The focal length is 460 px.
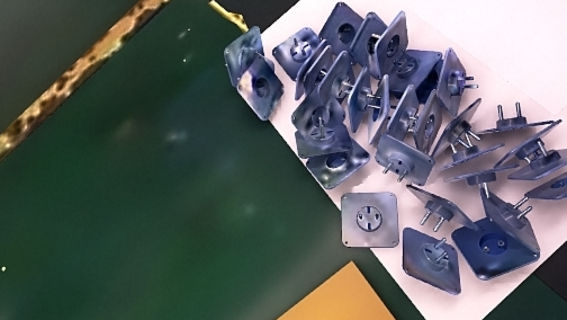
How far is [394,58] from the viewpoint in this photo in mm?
595

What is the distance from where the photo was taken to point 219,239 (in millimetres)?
583

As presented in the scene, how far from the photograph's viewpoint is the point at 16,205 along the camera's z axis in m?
0.656

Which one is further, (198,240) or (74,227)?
(74,227)

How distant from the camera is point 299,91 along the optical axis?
23.26 inches

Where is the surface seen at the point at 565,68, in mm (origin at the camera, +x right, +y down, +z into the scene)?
(332, -108, 569)

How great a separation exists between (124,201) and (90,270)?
10.1cm

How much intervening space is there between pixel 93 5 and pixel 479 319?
71.8 cm

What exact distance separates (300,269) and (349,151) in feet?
0.496

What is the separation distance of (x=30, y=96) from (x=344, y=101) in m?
0.497

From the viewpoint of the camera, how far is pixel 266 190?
0.592 metres

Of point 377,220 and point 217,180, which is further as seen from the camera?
point 217,180

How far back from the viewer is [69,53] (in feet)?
2.392

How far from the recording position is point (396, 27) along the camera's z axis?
565mm

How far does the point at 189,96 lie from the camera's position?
0.657 m

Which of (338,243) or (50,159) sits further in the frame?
(50,159)

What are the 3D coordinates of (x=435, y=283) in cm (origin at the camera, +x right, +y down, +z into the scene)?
(15.3, 12.5, 48.0)
